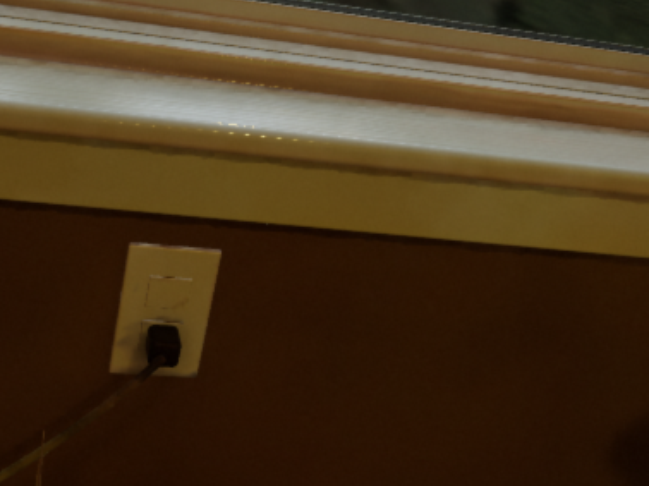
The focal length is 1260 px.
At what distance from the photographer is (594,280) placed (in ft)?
3.48

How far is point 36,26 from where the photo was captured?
91.1 cm

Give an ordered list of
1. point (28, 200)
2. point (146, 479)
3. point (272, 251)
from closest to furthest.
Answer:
point (28, 200), point (272, 251), point (146, 479)

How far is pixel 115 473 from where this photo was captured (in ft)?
3.45

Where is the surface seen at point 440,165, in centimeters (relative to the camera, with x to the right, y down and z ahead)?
(8.5, -5.6, 92.8)

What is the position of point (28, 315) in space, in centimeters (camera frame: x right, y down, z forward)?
(-22.6, 5.5, 95.8)

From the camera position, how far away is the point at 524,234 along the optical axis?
3.266 feet

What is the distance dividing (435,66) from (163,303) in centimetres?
29.0

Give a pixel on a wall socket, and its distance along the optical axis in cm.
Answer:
(165, 285), 96.3 cm

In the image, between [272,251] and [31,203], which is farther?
[272,251]

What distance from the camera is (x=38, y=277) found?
944 millimetres

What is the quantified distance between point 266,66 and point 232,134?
0.320 feet

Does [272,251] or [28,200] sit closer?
[28,200]

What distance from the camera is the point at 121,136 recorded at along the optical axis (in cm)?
86.1

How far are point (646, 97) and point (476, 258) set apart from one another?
0.677 feet

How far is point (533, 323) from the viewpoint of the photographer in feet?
3.50

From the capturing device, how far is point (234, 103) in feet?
3.01

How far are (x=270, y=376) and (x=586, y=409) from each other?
29.5 centimetres
